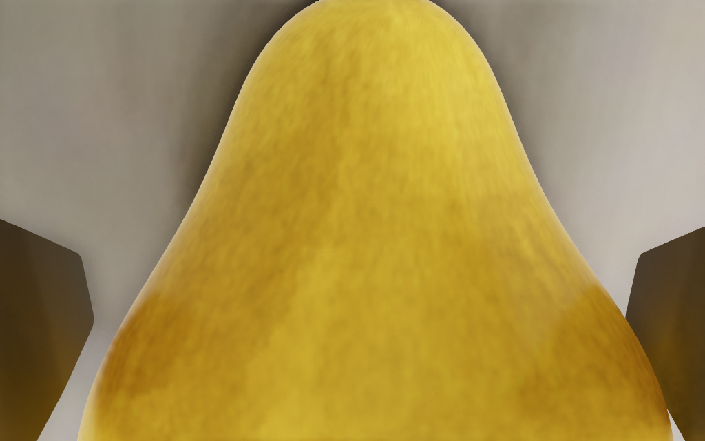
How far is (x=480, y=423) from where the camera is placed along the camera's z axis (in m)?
0.074

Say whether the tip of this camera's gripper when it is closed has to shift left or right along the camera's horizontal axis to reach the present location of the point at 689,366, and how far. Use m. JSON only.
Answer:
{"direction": "right", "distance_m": 0.037}

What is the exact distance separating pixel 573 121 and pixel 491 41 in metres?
0.020

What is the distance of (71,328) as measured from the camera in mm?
102

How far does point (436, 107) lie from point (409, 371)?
0.029 meters

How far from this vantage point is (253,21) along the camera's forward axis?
108mm

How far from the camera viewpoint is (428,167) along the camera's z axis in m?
0.084

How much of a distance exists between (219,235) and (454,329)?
2.8cm

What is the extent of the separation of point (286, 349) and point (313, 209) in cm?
1.5

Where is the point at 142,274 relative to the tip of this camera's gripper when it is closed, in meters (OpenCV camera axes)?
(-0.036, 0.000, 0.022)

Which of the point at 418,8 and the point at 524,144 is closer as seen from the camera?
the point at 418,8

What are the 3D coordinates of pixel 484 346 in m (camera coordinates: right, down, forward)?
(0.013, 0.012, 0.077)

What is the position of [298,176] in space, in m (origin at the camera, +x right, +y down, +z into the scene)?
(-0.006, -0.005, 0.084)

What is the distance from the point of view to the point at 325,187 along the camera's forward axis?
83 mm

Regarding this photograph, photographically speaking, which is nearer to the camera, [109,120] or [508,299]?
[508,299]

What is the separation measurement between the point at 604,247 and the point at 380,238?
72 mm

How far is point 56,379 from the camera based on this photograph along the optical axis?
0.317 feet

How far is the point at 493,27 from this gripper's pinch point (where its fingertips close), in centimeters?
4.2

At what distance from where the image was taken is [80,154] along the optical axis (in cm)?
11.6

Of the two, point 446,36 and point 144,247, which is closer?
point 446,36

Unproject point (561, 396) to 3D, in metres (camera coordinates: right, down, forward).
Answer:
(0.021, 0.017, 0.077)

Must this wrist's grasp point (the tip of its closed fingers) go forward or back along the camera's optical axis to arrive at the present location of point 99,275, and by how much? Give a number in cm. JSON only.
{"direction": "forward", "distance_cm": 2.1}

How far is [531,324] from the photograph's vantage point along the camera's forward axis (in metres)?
0.080

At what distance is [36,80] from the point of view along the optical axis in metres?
0.109

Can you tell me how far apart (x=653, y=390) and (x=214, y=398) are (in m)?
0.049
